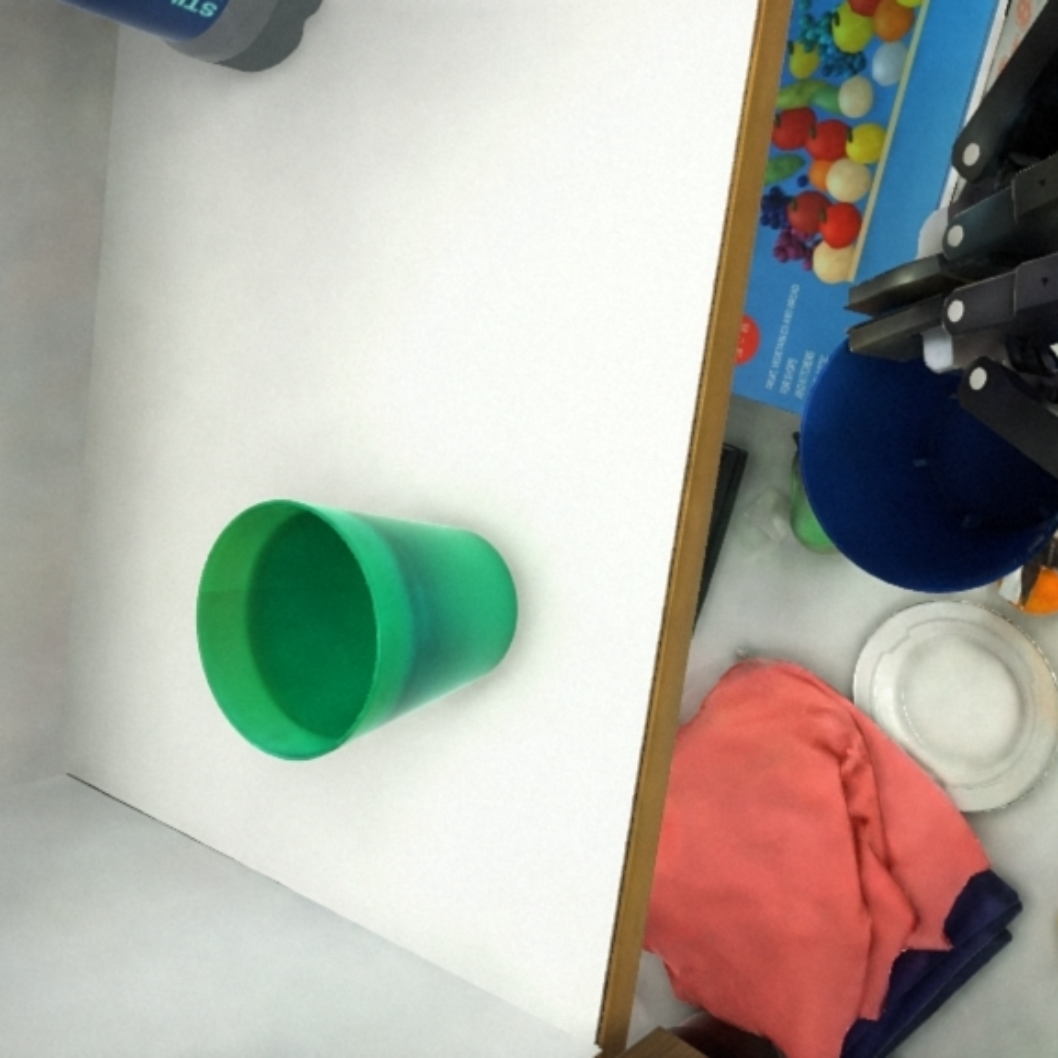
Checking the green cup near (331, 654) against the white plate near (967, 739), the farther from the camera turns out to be the white plate.
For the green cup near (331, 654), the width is 9.7 centimeters.
